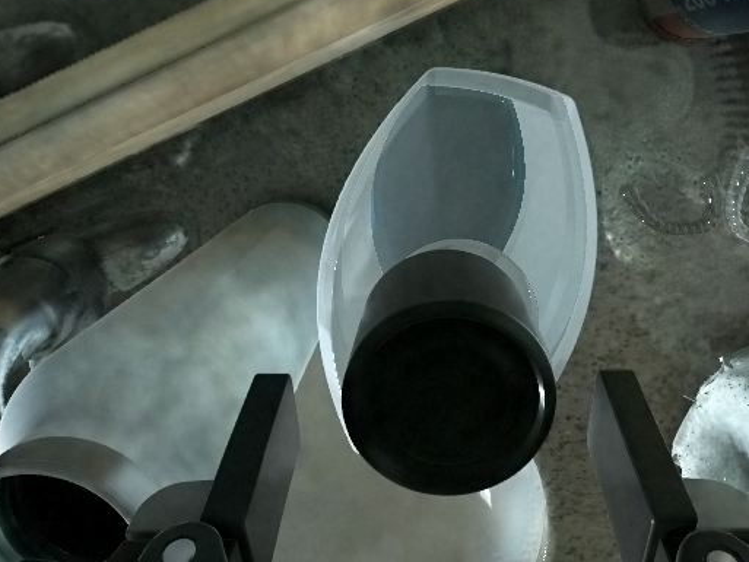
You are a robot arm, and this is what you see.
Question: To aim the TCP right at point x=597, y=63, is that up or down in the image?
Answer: Judging by the wrist camera, the tool tip reaches alignment with point x=597, y=63 by moving up.

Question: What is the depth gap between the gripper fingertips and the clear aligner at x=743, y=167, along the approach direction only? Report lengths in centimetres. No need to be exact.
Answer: The forward distance from the fingertips along the tool axis to the clear aligner at x=743, y=167 is 23 cm.

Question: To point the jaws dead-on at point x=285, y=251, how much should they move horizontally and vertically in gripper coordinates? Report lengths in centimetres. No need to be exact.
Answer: In the tool frame, pointing the fingers straight at point x=285, y=251 calls for a shift of 7 cm to the left and 4 cm down.

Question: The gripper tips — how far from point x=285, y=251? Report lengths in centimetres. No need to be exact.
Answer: The gap from the gripper tips to point x=285, y=251 is around 16 cm.

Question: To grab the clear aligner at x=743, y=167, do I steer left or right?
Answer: Relative to the end effector, the clear aligner at x=743, y=167 falls on the right.

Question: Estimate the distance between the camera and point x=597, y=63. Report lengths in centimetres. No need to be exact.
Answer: Along the camera's viewing axis, point x=597, y=63 is 36 cm out.

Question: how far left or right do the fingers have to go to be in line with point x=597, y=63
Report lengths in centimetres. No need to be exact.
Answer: The left/right gap between the gripper fingers and point x=597, y=63 measures 9 cm to the right.

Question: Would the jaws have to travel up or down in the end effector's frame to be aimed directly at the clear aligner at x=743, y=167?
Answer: To aim directly at the clear aligner at x=743, y=167, the end effector must shift, in its own frame, down.

